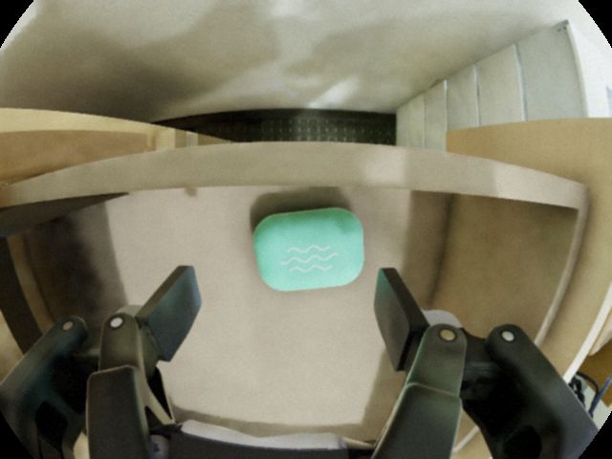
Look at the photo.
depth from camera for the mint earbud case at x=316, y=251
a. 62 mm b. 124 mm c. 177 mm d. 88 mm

b.

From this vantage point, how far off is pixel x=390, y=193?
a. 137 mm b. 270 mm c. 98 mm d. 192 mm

a.

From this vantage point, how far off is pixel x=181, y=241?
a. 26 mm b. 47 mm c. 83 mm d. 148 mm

d.

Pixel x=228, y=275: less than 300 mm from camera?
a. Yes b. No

a.

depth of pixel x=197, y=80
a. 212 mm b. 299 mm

b.

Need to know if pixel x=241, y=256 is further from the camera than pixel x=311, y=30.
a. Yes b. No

b.

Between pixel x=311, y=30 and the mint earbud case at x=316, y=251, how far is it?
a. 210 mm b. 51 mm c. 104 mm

a.

